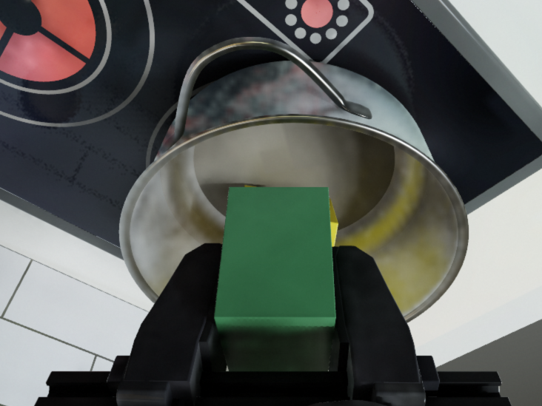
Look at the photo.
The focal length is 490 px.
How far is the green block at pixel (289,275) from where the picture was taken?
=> about 11.1 centimetres
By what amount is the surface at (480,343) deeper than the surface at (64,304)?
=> about 4.5 centimetres
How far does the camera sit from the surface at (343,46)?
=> about 17.4 centimetres
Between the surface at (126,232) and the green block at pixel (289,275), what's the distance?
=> about 7.7 centimetres
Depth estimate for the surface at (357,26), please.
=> about 16.9 centimetres
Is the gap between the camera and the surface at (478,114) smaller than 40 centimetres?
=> yes
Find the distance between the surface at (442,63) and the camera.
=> about 17.7 centimetres
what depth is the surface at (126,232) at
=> about 16.7 centimetres
